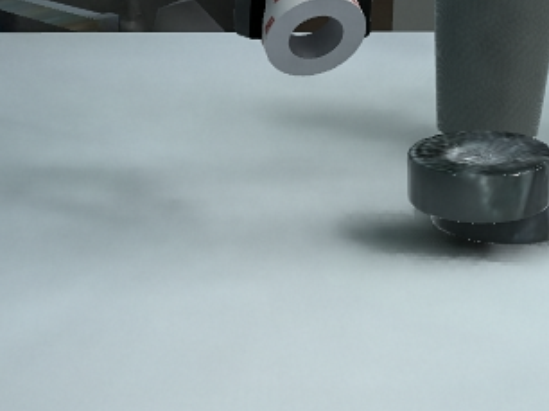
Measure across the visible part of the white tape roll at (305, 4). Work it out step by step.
Real size ≈ 4.5 cm
Edges: (263, 47), (356, 1)
Apparent size = √((356 - 263)² + (47 - 1)²) = 104 px
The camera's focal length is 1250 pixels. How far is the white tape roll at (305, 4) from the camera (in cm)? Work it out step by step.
Depth = focal length · real size / apparent size = 1250 · 4.5 / 104 = 54.1 cm
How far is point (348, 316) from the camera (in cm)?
49.3
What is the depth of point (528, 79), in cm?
76.3
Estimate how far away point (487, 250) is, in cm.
58.5
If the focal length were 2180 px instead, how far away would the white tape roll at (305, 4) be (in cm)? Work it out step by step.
Depth = focal length · real size / apparent size = 2180 · 4.5 / 104 = 94.3 cm
